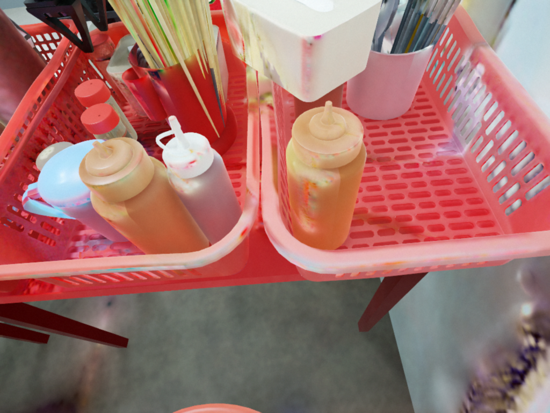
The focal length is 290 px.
Query: Is the red-lidded jar @ (96,87) further back in the scene than the red basket @ (326,266)? Answer yes or no.
Result: yes
Query: distance camera the spot at (438,34)
Give it in centimeters.
Result: 37.3 centimeters
Query: am i right that the spot at (369,73) is further from camera than the spot at (335,271)
Answer yes or no.
Result: yes
Query: Check the photo: how much farther is the spot at (278,59) than the spot at (266,227)? Give it in centimeters.
Result: 7.1 centimeters
Query: Now determine: the spot at (354,199) or the spot at (198,69), which is farther from the camera?
Result: the spot at (198,69)
Query: I want to know how far the red basket @ (326,266) is from the spot at (335,271). Give it in centimeters.
Result: 1.0 centimeters
